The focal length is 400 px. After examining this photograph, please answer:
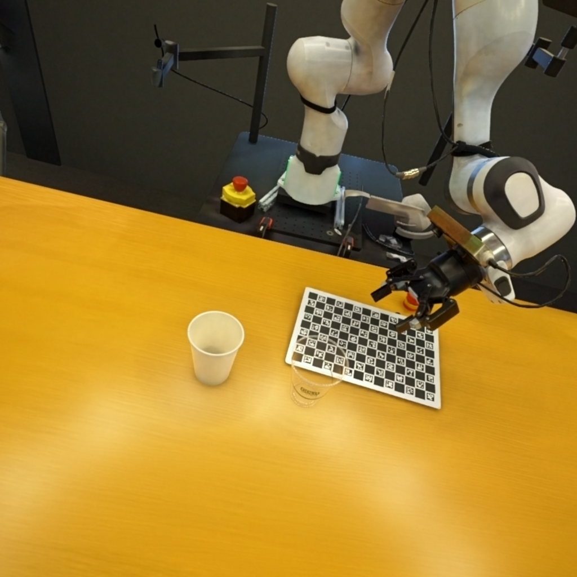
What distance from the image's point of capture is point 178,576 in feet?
1.624

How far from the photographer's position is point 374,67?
886mm

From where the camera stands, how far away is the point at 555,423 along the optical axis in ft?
2.547

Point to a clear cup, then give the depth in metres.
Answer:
(313,380), 0.723 metres

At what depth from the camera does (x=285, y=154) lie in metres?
1.397

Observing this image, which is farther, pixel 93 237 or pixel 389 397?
pixel 93 237

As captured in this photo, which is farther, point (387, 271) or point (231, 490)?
point (387, 271)

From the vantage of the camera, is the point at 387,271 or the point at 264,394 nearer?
the point at 264,394

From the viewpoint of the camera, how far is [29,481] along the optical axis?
535 mm

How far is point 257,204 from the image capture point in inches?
45.88

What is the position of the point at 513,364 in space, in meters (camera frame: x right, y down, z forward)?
(0.485, 0.165, 0.865)

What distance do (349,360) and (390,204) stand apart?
19.25 inches

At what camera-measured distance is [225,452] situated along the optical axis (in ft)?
2.008

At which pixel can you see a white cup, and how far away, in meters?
(205, 337), 0.691 meters

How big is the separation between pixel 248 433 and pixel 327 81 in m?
0.752

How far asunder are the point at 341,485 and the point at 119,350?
0.433 metres

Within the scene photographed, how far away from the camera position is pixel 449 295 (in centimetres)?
67.2

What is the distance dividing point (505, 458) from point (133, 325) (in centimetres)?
70.7

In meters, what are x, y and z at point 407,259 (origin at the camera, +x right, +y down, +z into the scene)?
(0.323, -0.079, 1.091)
